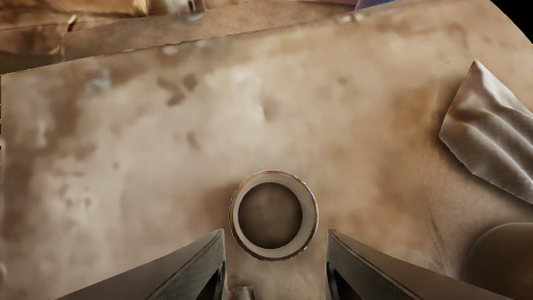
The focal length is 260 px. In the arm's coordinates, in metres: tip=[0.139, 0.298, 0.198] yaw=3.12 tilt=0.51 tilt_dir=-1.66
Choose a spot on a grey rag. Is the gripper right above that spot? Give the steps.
Grey rag: pixel (497, 141)
Spot straight below the gripper: (264, 230)
Offset right in the picture ~ 0.201 m
Offset up in the picture ~ 0.074 m
Picture right, in the arm's axes = (cos(yaw), sin(yaw)) = (cos(3.12), sin(3.12)) = (-1.000, 0.022)
Picture up, in the arm's axes = (-sin(yaw), cos(yaw)) = (-0.022, -1.000)
Move = offset right * picture right + offset up * picture up = 0.201 * (-1.000, 0.022) + 0.074 * (-0.022, -1.000) = (-0.203, -0.070) m
New position = tip + move = (0.139, 0.298) + (-0.203, -0.070) = (-0.064, 0.228) m
Length of the move = sqrt((-0.203)**2 + (-0.070)**2) = 0.215 m
Lined up (within 0.02 m)? 0.215 >= 0.02, so no
